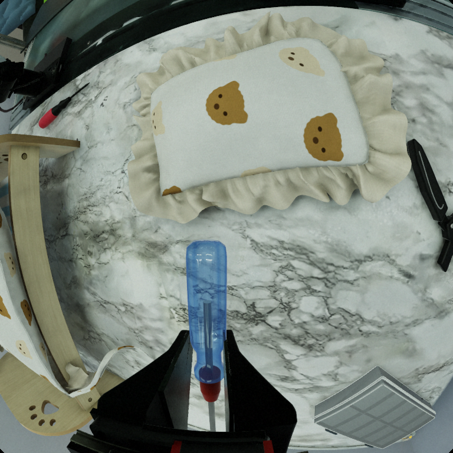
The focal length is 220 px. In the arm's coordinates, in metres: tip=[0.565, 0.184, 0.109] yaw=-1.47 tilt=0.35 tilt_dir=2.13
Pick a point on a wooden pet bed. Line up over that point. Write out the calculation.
Wooden pet bed: at (55, 337)
Going straight down, the gripper lands at: (249, 282)
Gap right in the image ≈ -0.280 m
Gap up in the image ≈ -0.113 m
Image right, in the arm's axes = (cos(yaw), sin(yaw)) = (cos(-1.47), sin(-1.47)) = (0.101, -0.995)
Image up, in the arm's axes = (-sin(yaw), cos(yaw)) = (0.995, 0.101)
Move = gap right × image right + gap up × image up = -0.280 × (0.101, -0.995) + (-0.113) × (0.995, 0.101) = (-0.141, 0.267) m
Target = tip + move = (0.565, 0.184) + (-0.141, 0.267) = (0.424, 0.451) m
Length of the move = √((-0.141)² + 0.267²) = 0.302 m
Lined up already (within 0.02 m)? 0.302 ≥ 0.02, so no
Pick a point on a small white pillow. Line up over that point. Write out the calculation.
Small white pillow: at (337, 124)
Going straight down, the gripper lands at: (249, 282)
Gap right in the image ≈ 0.079 m
Gap up in the image ≈ 0.152 m
Image right, in the arm's axes = (cos(yaw), sin(yaw)) = (cos(-1.47), sin(-1.47)) = (0.101, -0.995)
Image up, in the arm's axes = (-sin(yaw), cos(yaw)) = (0.995, 0.101)
Move = gap right × image right + gap up × image up = 0.079 × (0.101, -0.995) + 0.152 × (0.995, 0.101) = (0.159, -0.063) m
Target = tip + move = (0.565, 0.184) + (0.159, -0.063) = (0.724, 0.121) m
Length of the move = √(0.159² + (-0.063)²) = 0.171 m
Lined up already (within 0.02 m)? 0.171 ≥ 0.02, so no
